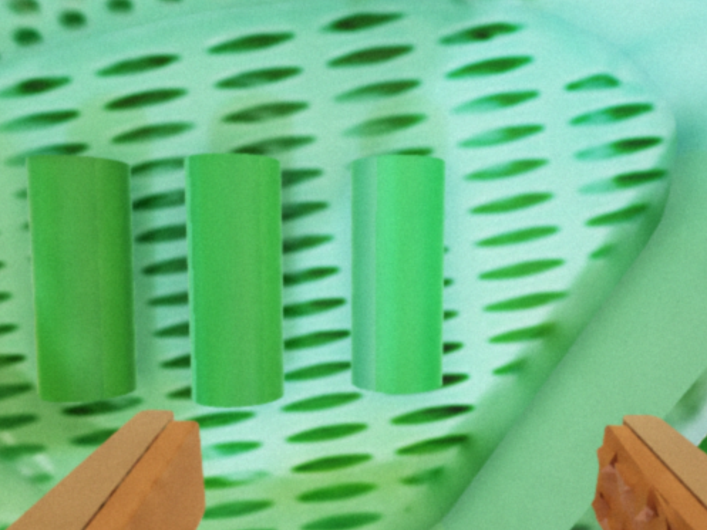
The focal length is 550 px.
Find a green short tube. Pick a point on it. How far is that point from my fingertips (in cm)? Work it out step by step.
Where the fingertips would meet: pixel (395, 468), depth ≈ 6.5 cm
Green short tube: pixel (97, 328), depth ≈ 17.3 cm
Forward = object depth − fingertip depth = 17.3 − 6.5 = 10.8 cm
Right of the fingertips ≈ -8.7 cm
Down from the fingertips ≈ -1.2 cm
Straight-line distance = √(forward² + right² + down²) = √(10.8² + (-8.7)² + (-1.2)²) = 13.9 cm
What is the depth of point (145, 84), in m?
0.193
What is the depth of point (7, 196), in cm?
19.8
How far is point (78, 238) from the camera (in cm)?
16.8
